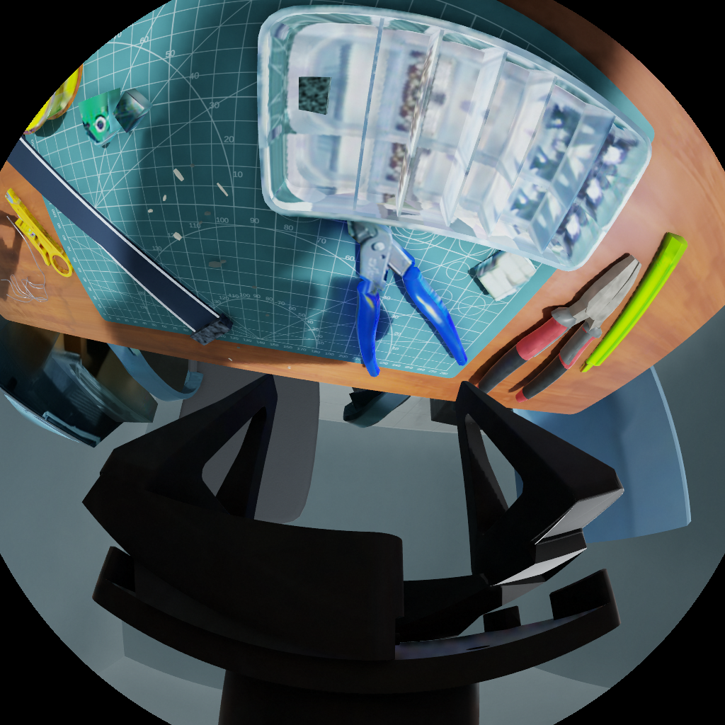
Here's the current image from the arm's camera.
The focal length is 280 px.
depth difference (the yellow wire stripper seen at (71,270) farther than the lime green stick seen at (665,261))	0.028 m.
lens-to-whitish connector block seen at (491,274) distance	0.121 m.
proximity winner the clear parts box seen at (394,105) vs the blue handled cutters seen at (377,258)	The clear parts box.
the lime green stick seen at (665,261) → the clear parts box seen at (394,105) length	0.172 m.
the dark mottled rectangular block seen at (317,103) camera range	0.062 m.
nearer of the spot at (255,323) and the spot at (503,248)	The spot at (503,248).
